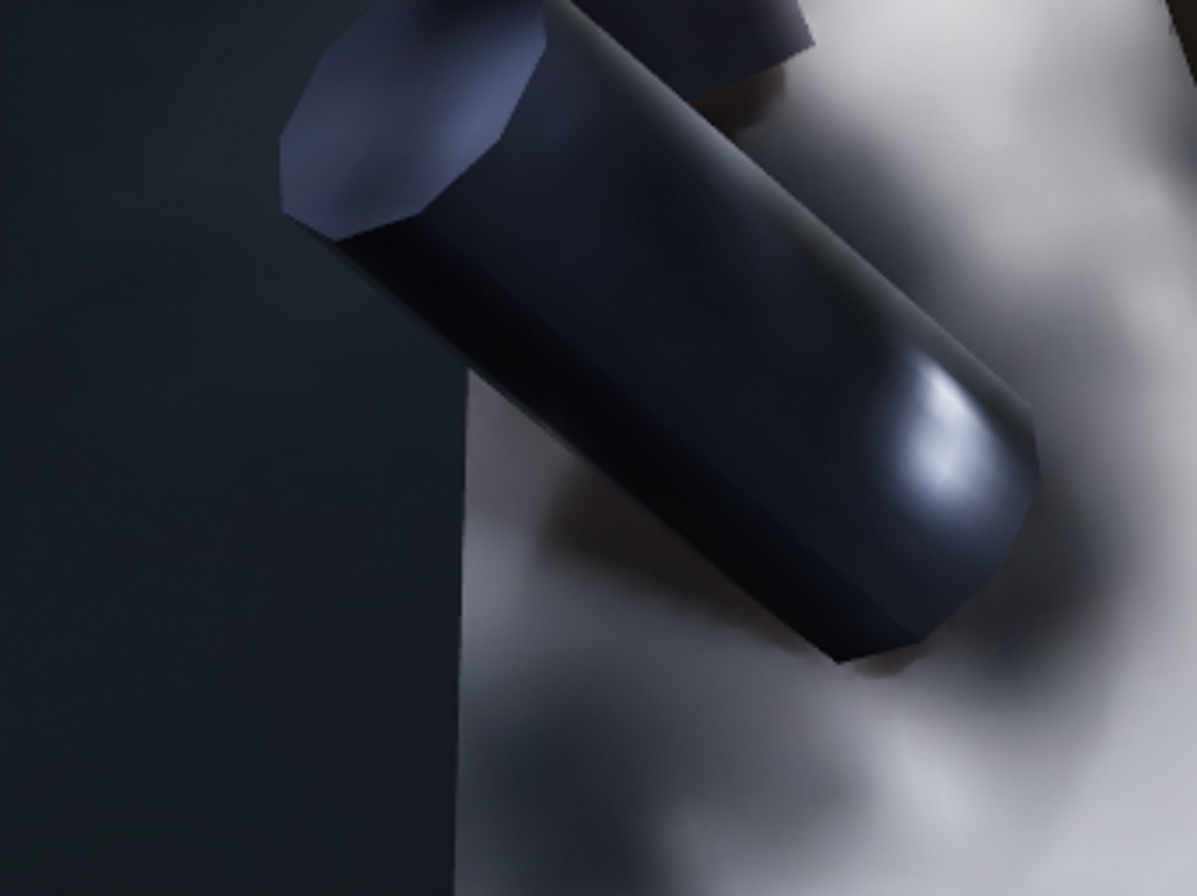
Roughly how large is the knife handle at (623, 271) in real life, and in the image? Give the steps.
True size ≈ 4.8 cm
Opposite edges: (341, 35), (990, 579)
Apparent size = sqrt((990 - 341)^2 + (579 - 35)^2) = 847 px
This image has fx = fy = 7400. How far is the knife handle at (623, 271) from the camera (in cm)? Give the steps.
Depth = focal length * true size / apparent size = 7400 * 4.8 / 847 = 41.9 cm
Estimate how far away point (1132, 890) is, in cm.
41.7
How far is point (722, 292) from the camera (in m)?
0.401
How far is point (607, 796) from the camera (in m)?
0.414
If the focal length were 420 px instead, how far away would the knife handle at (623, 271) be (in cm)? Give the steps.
Depth = focal length * true size / apparent size = 420 * 4.8 / 847 = 2.4 cm
